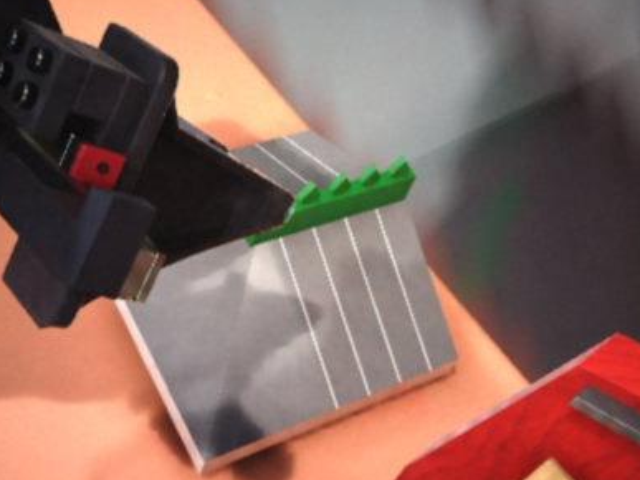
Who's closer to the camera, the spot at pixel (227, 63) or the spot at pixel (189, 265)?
the spot at pixel (189, 265)
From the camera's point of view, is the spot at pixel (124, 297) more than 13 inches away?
no
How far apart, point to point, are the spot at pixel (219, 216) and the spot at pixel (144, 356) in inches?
4.8 inches
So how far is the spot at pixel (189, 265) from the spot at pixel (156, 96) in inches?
6.8 inches
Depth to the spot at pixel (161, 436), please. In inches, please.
14.0 inches
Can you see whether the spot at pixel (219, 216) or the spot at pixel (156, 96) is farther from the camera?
the spot at pixel (219, 216)
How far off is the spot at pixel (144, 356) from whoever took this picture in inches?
14.3 inches
